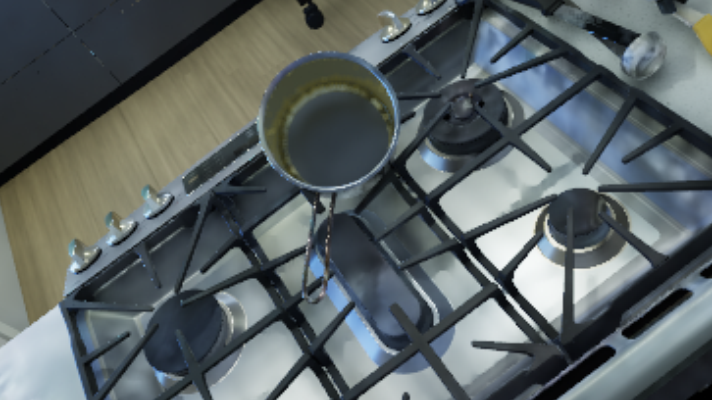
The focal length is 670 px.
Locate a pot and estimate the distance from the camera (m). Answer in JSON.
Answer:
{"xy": [312, 138], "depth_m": 0.901}

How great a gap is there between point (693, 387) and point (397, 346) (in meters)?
0.32

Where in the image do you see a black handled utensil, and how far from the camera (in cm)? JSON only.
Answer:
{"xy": [603, 30], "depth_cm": 90.0}

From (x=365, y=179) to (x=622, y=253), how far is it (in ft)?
1.01

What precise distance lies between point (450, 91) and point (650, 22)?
0.905ft

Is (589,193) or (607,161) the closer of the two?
(589,193)

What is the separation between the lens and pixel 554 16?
96.6 cm

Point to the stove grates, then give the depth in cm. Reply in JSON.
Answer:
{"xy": [605, 324], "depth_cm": 64.5}

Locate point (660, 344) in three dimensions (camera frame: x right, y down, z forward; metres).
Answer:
(0.274, 0.130, 0.584)

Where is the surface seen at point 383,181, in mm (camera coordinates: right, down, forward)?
(36, -23, 850)

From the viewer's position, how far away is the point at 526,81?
0.93 meters

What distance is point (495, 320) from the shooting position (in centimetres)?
76.8

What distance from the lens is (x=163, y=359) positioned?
0.87 m

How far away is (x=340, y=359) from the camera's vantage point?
2.678 feet

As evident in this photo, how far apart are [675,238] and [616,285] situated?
86 millimetres

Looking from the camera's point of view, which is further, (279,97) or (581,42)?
(581,42)

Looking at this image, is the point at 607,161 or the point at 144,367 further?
the point at 144,367

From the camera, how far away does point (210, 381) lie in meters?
0.87

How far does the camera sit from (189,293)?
3.009ft

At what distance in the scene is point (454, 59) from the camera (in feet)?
3.32
